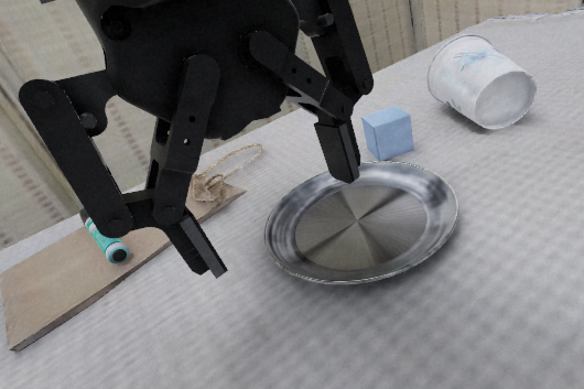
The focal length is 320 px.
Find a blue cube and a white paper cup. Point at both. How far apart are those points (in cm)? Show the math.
Blue cube: at (388, 129), depth ≈ 28.8 cm
White paper cup: at (483, 88), depth ≈ 27.1 cm
Gap across the image ≈ 8.2 cm
Depth gap = 28.8 − 27.1 = 1.7 cm
Total distance = √(gap across the image² + depth gap²) = √(8.2² + 1.7²) = 8.4 cm
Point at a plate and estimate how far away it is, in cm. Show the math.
Position in the image: (387, 238)
Opposite edges: (265, 247), (457, 199)
Size in the image = √((457 − 265)² + (247 − 199)²) = 198 px
Actual size ≈ 13.4 cm
Distance from the camera = focal length × actual size ÷ size in the image = 320 × 13.4 ÷ 198 = 21.7 cm
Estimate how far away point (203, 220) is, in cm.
29.8
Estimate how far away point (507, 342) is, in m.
0.139
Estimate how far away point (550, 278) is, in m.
0.159
